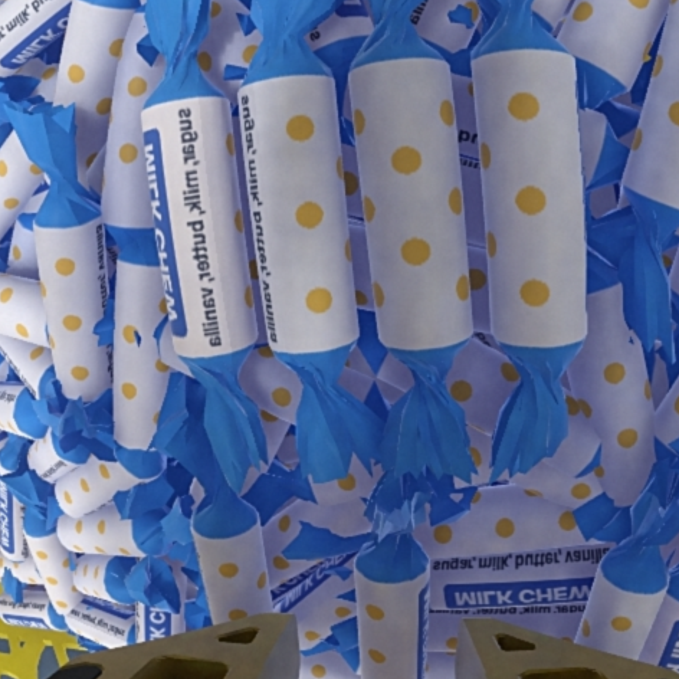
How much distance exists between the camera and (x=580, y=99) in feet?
0.23

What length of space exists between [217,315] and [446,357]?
30 millimetres

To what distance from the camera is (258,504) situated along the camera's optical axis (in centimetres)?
10.0

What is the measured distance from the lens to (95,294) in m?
0.09

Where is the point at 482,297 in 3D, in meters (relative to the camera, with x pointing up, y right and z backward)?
(0.006, 0.019, -0.077)

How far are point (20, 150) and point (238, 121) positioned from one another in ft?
0.16

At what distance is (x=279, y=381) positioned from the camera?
0.294 feet

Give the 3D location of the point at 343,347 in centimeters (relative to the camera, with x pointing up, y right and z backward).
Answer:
(-0.1, 0.0, -7.5)

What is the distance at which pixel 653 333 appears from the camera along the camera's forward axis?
0.07 metres

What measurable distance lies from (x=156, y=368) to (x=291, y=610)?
0.06 m

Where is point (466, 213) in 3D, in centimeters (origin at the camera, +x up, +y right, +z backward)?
(1.7, 1.6, -7.5)

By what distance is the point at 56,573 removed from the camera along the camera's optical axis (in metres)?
0.14

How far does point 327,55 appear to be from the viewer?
2.92 inches

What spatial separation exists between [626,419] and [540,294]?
2.8 centimetres

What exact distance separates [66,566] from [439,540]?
0.10m

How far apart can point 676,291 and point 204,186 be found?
0.220 ft

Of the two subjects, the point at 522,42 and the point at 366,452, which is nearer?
the point at 522,42

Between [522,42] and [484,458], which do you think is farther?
[484,458]

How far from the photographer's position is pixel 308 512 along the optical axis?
0.10 meters

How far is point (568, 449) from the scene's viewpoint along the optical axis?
80 mm
